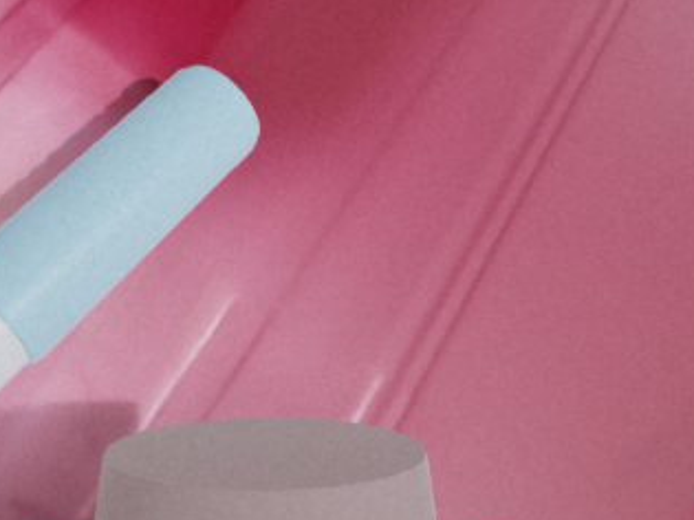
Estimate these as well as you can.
How far away does the spot at pixel 327,514 sit from the point where this was shot (inches)? Just the number. 5.5
Which object has the greater depth, the spot at pixel 239,430 or the spot at pixel 91,289? spot at pixel 91,289
I'd like the distance from the camera to the spot at pixel 135,181. In inches, please. Just the number. 8.5
In this picture, how far from the camera is the spot at pixel 144,106 (inches)? Just the number. 9.0
Can you estimate how far the spot at pixel 91,289 is from the spot at pixel 135,181 (inches)? Just the number. 1.0
If I drew a straight line from the spot at pixel 239,430 to the spot at pixel 327,514, how long would it be (inches)? Just the number. 1.6
In this image, is the spot at pixel 104,208 over 4.4 inches away from the camera? (yes/no) Yes
